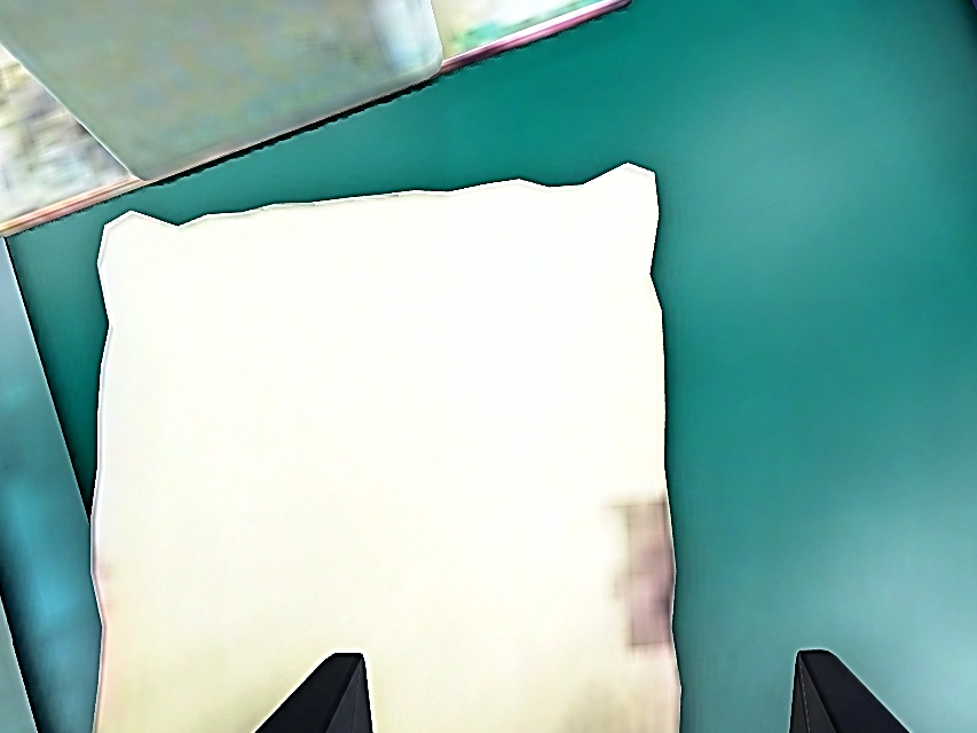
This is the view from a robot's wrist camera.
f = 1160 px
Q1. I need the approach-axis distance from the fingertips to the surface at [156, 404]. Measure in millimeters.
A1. 50 mm.

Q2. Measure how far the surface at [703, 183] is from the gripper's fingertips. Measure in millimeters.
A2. 81 mm.

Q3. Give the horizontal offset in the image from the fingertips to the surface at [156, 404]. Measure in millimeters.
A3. Left: 56 mm.

